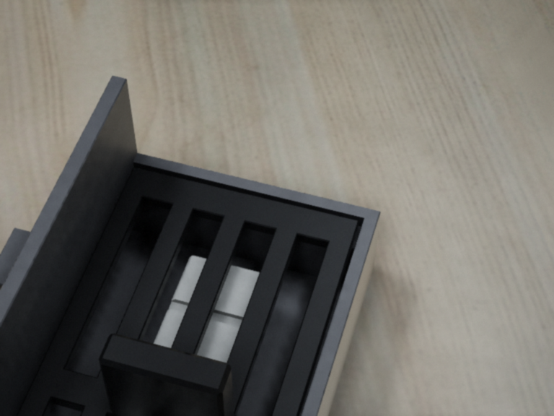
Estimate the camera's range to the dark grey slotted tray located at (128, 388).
26.0 centimetres.

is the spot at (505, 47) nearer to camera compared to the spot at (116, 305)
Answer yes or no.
No.

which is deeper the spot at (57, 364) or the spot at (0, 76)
The spot at (0, 76).

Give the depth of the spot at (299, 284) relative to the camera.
31.9 centimetres.

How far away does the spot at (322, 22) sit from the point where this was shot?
38.5 centimetres.

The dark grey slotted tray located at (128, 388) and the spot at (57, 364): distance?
2.9 centimetres.

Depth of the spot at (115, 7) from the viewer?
38.9 centimetres.

